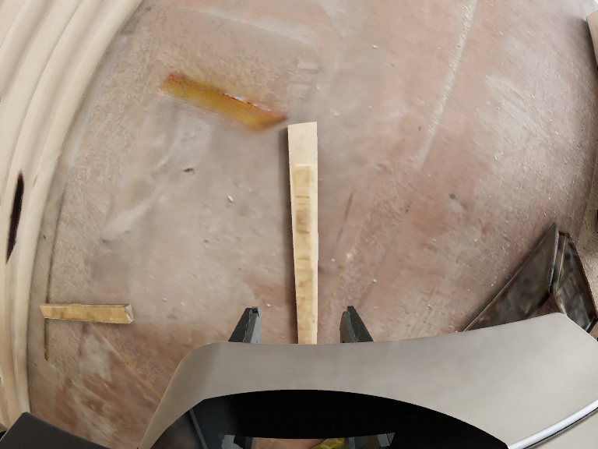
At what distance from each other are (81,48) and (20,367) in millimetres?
293

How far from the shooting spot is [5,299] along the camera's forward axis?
14.9 centimetres

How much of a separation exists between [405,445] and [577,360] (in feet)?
0.065

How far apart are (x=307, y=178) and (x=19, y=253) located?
226mm

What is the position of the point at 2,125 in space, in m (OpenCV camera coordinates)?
(-0.188, -0.063, 0.109)

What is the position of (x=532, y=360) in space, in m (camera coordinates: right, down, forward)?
(0.017, 0.010, 0.015)

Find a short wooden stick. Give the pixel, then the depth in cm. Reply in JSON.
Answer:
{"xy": [122, 316], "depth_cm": 16.7}

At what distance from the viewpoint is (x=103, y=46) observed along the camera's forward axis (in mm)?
150

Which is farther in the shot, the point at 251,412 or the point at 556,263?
the point at 556,263

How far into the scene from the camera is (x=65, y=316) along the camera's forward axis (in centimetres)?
16.8

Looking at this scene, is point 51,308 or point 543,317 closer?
point 543,317

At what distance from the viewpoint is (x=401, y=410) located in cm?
2.2

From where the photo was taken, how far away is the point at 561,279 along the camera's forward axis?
16.1cm

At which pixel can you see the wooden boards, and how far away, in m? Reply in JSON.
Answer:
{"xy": [70, 29], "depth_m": 0.122}

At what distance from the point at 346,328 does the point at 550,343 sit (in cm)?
9.4

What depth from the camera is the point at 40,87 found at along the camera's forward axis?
0.411ft

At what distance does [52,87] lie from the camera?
0.445ft

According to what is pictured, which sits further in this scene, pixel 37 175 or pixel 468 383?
pixel 37 175

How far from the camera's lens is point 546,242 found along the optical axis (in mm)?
161
